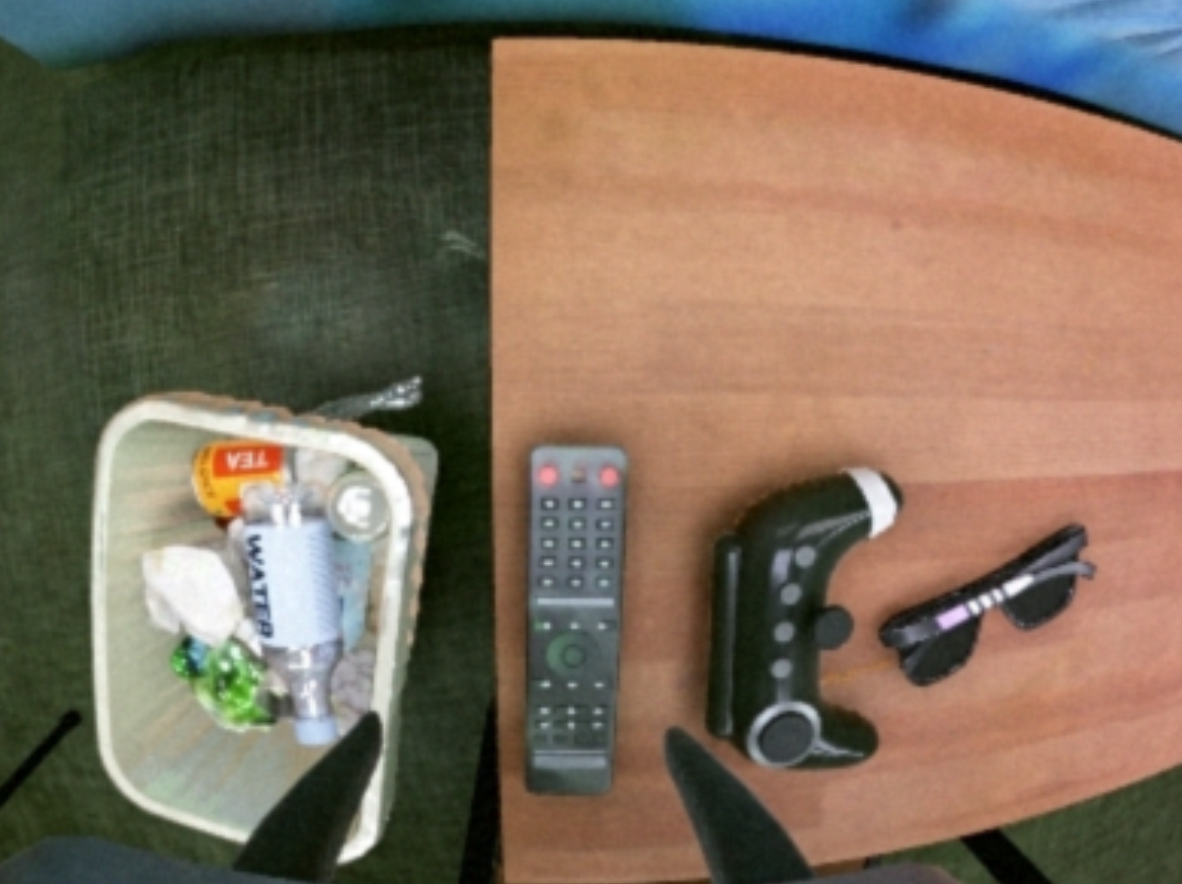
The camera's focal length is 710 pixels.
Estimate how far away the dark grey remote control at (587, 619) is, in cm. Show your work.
Actual span ≈ 4.4 cm
Opposite edges: (526, 618), (622, 621)
Span in pixels = √((622 - 526)² + (621 - 618)²) = 96 px
Depth = focal length · actual span / span in pixels = 710 · 4.4 / 96 = 32.5 cm
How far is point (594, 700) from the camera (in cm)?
31.5
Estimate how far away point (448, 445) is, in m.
0.789
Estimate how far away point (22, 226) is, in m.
0.779
